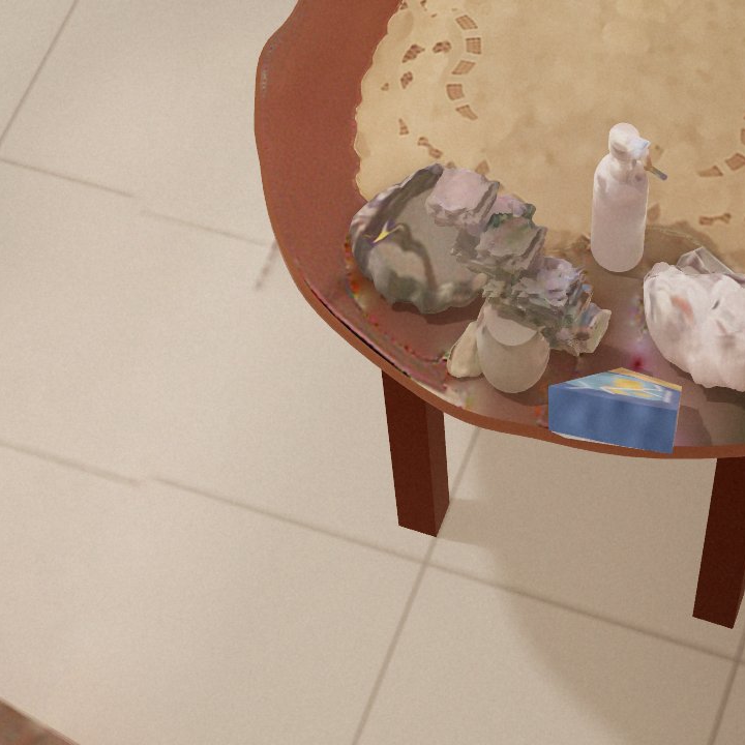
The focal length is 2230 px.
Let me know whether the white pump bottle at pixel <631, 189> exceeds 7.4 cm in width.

No

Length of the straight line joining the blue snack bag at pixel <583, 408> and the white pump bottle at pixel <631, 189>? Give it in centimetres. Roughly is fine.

20 cm

